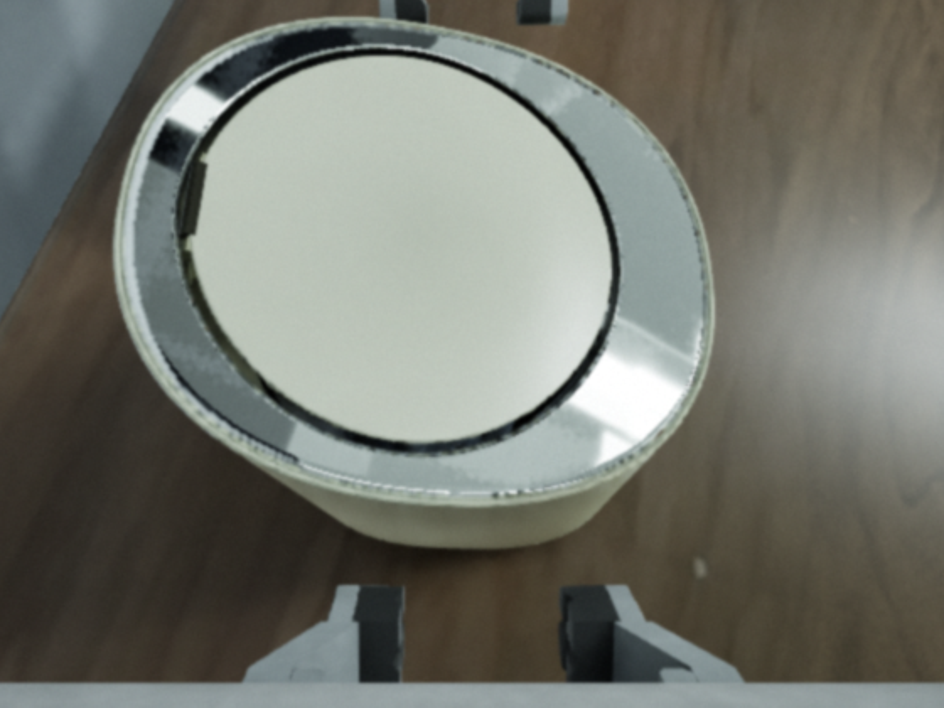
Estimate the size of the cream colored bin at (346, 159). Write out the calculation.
Physical size ≈ 14.3 cm
Edges: (160, 98), (669, 437)
Size in pixels = √((669 - 160)² + (437 - 98)²) = 612 px
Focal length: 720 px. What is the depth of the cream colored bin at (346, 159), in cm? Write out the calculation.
Depth = focal length × physical size / size in pixels = 720 × 14.3 / 612 = 16.8 cm
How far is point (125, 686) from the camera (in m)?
0.11
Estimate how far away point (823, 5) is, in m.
0.37
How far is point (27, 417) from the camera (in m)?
0.30
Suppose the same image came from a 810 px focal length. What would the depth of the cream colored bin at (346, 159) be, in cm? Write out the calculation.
Depth = focal length × physical size / size in pixels = 810 × 14.3 / 612 = 18.9 cm
